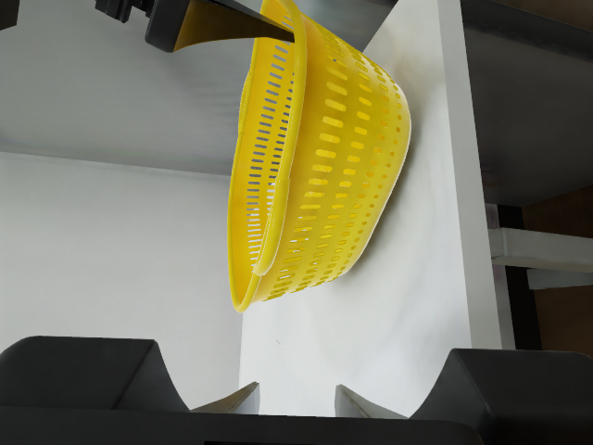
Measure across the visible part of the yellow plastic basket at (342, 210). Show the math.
True span ≈ 14.9 cm
Edges: (304, 288), (336, 35)
Span in pixels = sqrt((336 - 304)^2 + (288 - 35)^2) = 255 px
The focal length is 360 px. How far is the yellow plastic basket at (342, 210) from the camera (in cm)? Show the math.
Distance from the camera = focal length * true span / span in pixels = 360 * 14.9 / 255 = 21.0 cm
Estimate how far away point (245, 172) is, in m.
0.370
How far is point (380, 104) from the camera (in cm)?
18.7
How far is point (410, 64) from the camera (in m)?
0.226
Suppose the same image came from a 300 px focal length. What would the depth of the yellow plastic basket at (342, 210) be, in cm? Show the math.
Distance from the camera = focal length * true span / span in pixels = 300 * 14.9 / 255 = 17.5 cm
